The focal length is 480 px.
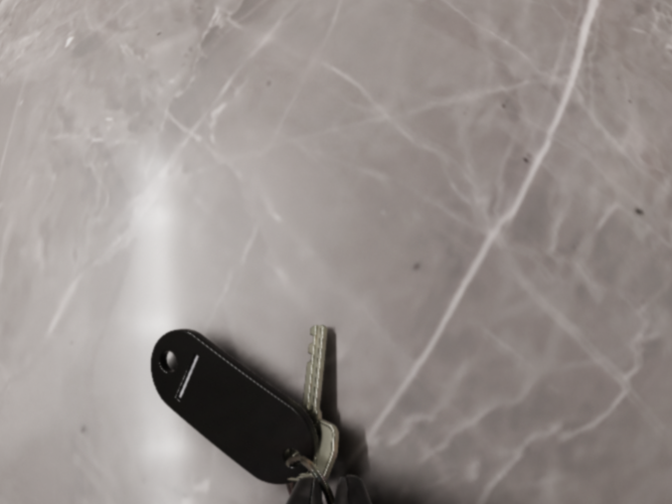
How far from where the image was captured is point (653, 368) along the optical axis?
9.5 cm

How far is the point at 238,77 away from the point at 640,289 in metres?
0.132

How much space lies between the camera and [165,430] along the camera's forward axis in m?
0.116

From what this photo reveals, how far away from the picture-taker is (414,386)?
107mm

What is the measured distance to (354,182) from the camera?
0.412 ft

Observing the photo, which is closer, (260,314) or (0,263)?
(260,314)

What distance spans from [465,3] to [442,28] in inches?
0.53

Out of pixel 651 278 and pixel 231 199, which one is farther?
pixel 231 199

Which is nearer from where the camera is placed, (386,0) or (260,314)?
(260,314)

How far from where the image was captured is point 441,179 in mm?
121

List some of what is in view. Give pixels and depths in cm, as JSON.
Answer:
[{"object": "black key tag", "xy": [273, 419], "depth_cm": 10.3}]

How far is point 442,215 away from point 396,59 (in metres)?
0.051

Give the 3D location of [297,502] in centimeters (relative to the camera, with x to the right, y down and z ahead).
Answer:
(-0.6, 4.6, 8.1)

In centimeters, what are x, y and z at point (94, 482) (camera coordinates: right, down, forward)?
(-6.6, 6.7, 11.5)

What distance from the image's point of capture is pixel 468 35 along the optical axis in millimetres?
132

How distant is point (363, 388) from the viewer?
0.109 meters

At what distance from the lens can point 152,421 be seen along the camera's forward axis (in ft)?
0.384

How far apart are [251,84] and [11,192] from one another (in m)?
0.103
